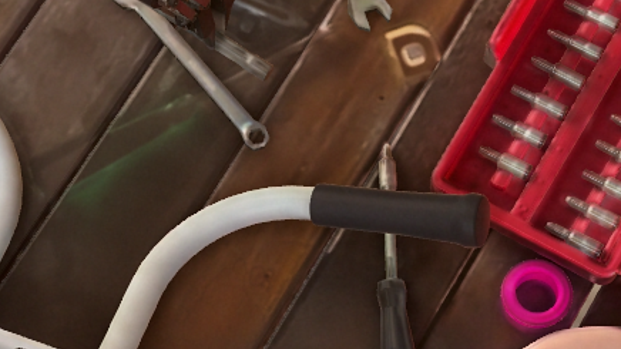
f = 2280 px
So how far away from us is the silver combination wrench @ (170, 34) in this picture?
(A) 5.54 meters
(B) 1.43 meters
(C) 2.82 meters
(B)

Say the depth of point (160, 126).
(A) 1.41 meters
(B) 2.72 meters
(A)

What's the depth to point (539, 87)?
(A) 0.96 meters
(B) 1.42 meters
(B)

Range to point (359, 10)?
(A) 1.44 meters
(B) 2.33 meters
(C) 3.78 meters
(A)

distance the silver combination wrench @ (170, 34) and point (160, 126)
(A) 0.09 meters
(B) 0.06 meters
(B)

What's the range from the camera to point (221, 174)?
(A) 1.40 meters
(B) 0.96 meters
(A)

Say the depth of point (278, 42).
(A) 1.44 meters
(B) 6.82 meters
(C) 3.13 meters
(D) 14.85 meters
(A)

